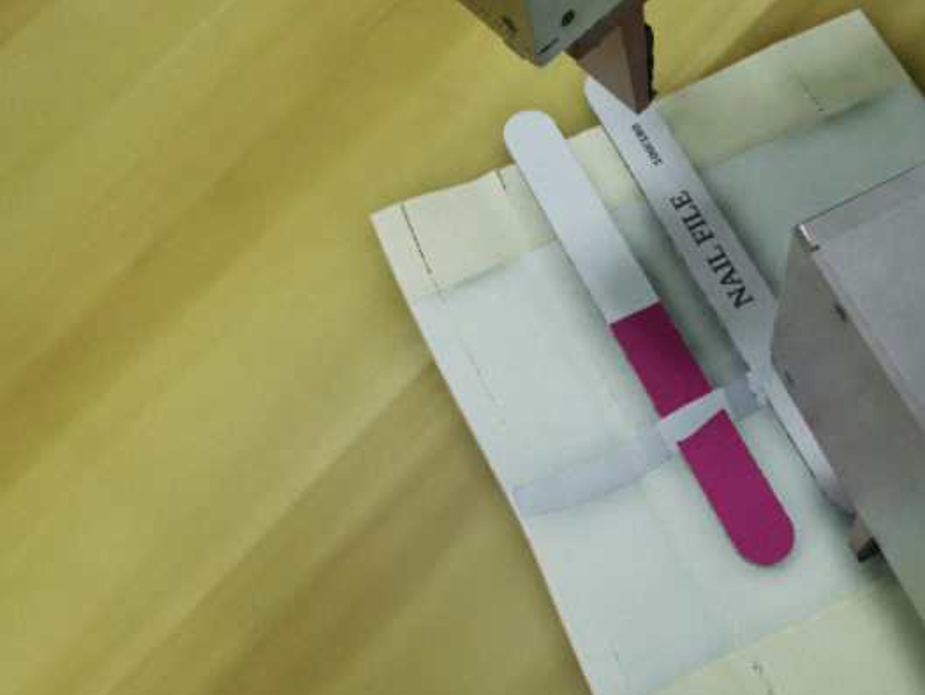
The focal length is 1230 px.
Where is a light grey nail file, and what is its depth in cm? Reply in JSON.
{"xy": [689, 231], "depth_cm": 41.5}
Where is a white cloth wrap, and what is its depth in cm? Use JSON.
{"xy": [851, 632], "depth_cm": 36.3}
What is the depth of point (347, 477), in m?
0.416
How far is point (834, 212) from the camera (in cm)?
24.3
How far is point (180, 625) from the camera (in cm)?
40.8
